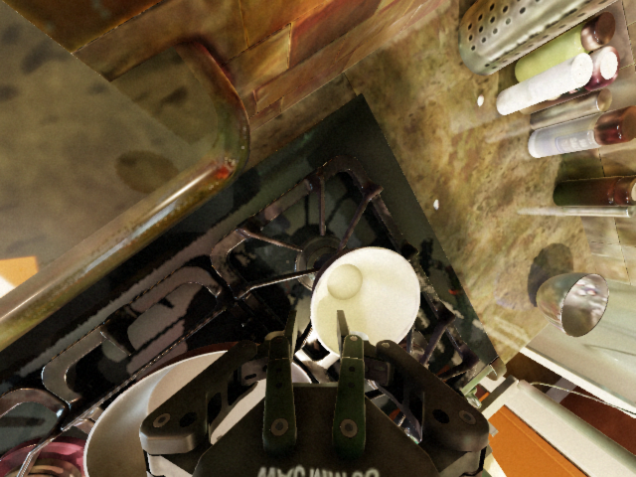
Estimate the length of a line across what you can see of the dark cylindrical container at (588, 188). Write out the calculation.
Physical size: about 4.7 cm
Edge pixels: (588, 178), (588, 206)
Apparent size = 206 - 178 = 28 px
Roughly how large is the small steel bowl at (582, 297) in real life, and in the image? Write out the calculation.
Physical size: about 12.5 cm
Edge pixels: (572, 272), (572, 336)
Apparent size = 336 - 272 = 64 px
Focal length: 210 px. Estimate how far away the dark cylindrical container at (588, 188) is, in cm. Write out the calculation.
Depth = focal length * physical size / apparent size = 210 * 4.7 / 28 = 35.2 cm
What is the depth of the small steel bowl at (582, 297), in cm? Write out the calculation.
Depth = focal length * physical size / apparent size = 210 * 12.5 / 64 = 41.0 cm
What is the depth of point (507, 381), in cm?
63.0
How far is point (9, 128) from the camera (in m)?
0.091
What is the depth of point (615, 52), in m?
0.270
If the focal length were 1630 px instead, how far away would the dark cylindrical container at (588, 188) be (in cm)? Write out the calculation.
Depth = focal length * physical size / apparent size = 1630 * 4.7 / 28 = 273.6 cm
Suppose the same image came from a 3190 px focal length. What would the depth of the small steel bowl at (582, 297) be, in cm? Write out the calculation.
Depth = focal length * physical size / apparent size = 3190 * 12.5 / 64 = 623.0 cm
